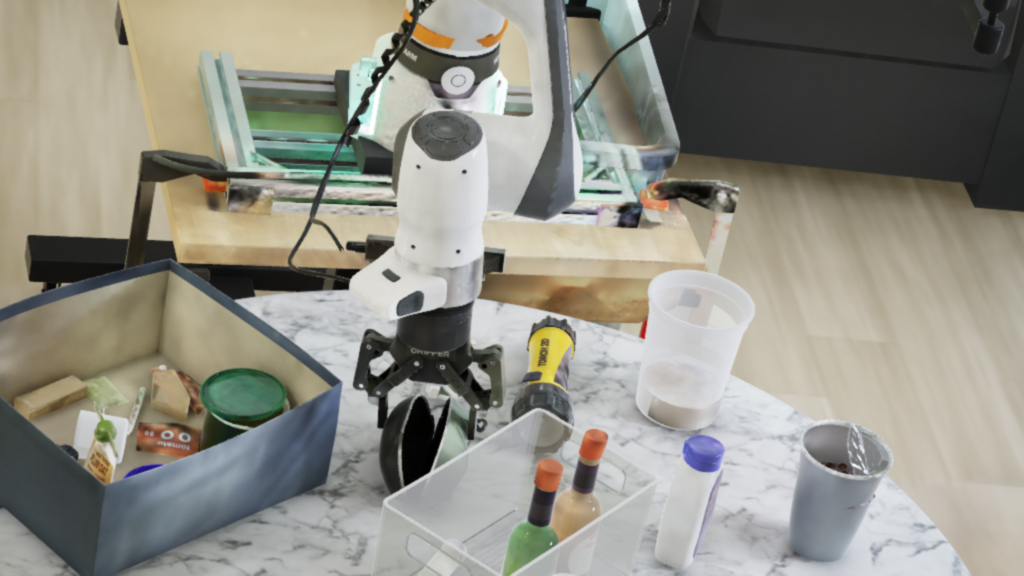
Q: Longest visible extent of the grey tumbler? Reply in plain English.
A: Approximately 0.14m.
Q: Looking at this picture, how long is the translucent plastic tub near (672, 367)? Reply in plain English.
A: Roughly 0.17m.
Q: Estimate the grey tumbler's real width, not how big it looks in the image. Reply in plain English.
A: It's about 0.08m across.
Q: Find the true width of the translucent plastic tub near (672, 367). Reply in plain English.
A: 0.10m
